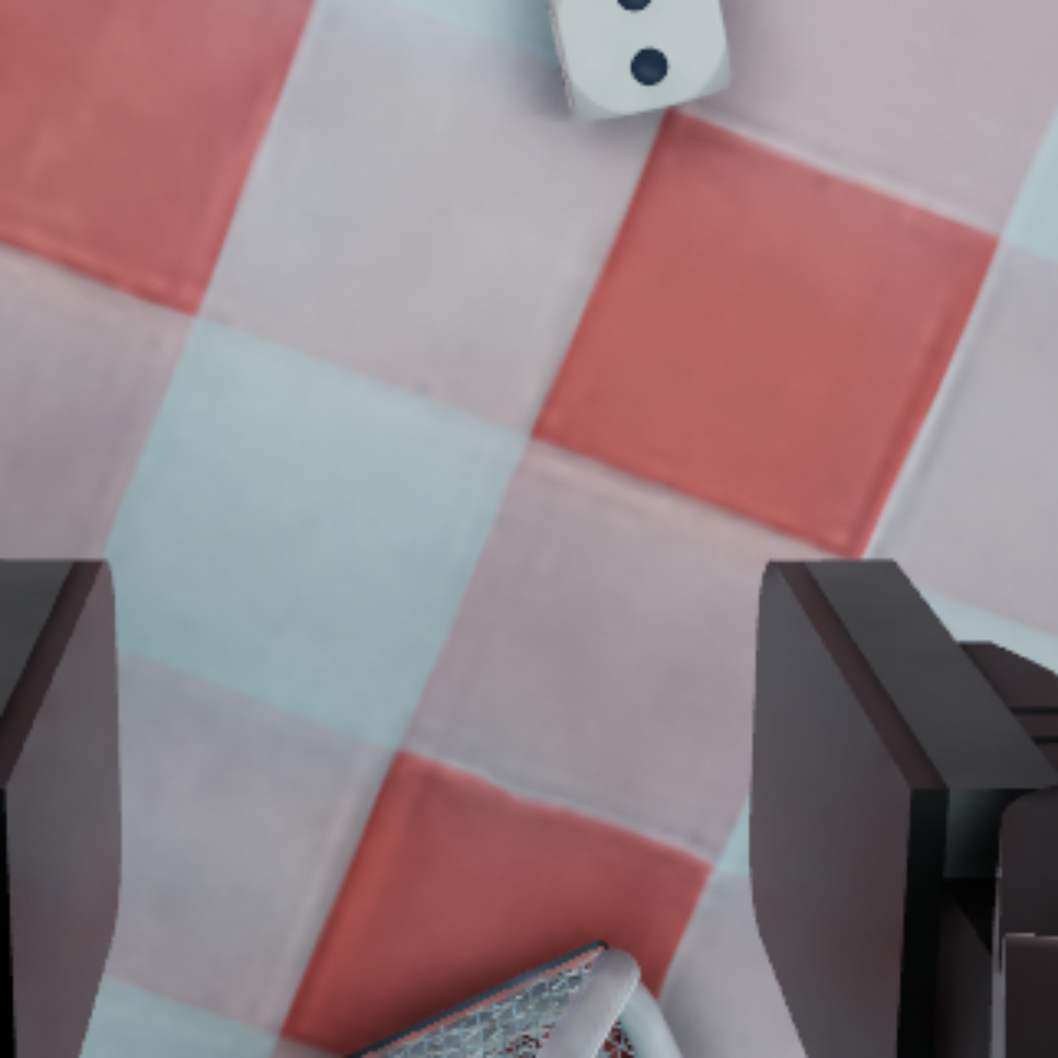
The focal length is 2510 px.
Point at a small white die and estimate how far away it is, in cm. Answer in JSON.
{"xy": [671, 18], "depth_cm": 25.8}
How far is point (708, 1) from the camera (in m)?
0.26
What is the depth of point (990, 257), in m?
0.28
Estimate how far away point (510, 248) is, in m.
0.28
